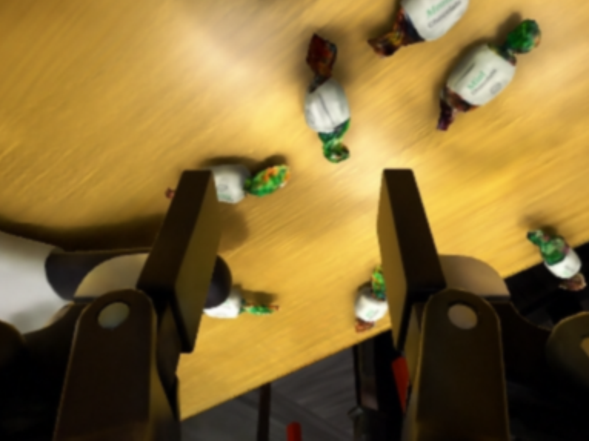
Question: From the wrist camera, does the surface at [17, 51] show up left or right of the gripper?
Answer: My answer: left.

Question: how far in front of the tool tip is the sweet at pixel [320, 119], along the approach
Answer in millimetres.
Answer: Around 75 millimetres to go.

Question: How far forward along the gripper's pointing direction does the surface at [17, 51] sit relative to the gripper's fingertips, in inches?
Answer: 3.7 inches forward.

